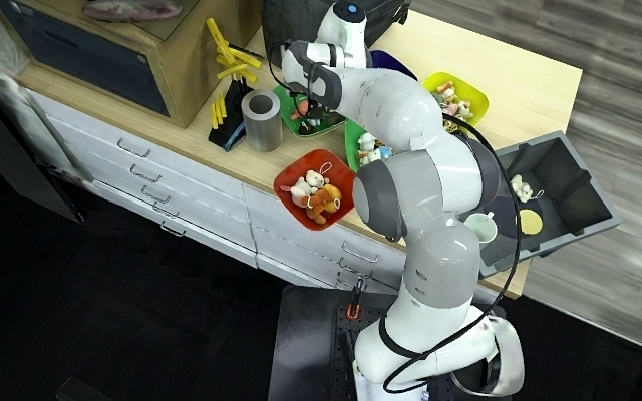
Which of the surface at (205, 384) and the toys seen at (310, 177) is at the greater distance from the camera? surface at (205, 384)
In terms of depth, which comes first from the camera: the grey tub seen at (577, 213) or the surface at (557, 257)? grey tub seen at (577, 213)
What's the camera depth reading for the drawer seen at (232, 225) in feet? 5.6
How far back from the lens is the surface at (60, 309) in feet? 6.6
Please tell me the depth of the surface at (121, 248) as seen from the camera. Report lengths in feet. 7.0
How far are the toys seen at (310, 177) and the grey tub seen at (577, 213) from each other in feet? 2.3
